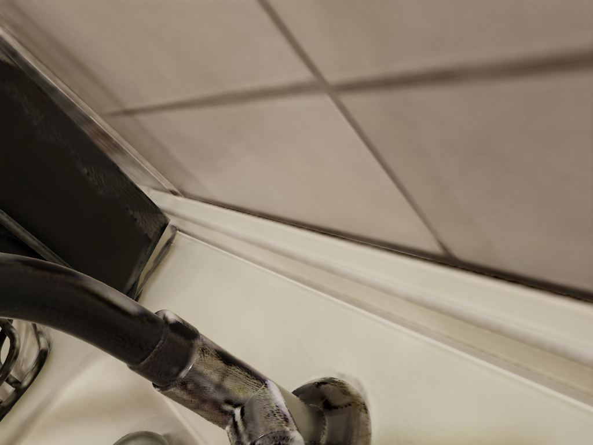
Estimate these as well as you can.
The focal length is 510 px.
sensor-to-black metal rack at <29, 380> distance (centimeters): 40
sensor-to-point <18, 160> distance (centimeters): 32
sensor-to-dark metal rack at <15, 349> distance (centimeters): 40
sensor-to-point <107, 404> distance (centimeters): 38
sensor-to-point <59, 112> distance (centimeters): 33
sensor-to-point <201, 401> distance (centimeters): 16
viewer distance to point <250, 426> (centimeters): 16
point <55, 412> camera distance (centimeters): 38
